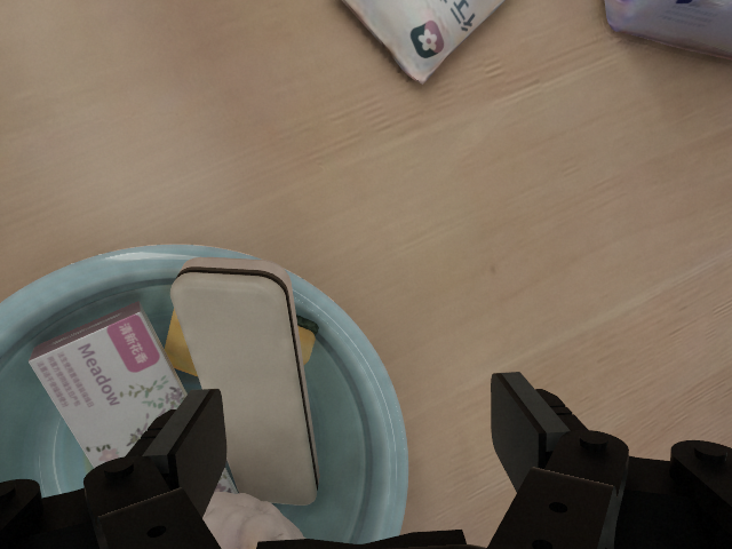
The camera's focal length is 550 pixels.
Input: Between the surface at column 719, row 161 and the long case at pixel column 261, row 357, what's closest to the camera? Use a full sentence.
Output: From the camera's viewpoint, the closer of the surface at column 719, row 161 and the long case at pixel column 261, row 357 is the long case at pixel column 261, row 357.
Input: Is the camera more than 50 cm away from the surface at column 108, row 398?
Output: no
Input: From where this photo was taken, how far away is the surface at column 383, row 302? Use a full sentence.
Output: Looking through the camera, the surface at column 383, row 302 is about 35.3 cm away.
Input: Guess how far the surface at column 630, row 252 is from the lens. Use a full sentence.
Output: The surface at column 630, row 252 appears at a camera distance of 39.3 cm.
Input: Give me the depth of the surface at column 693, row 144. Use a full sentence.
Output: The depth at the surface at column 693, row 144 is 40.4 cm.
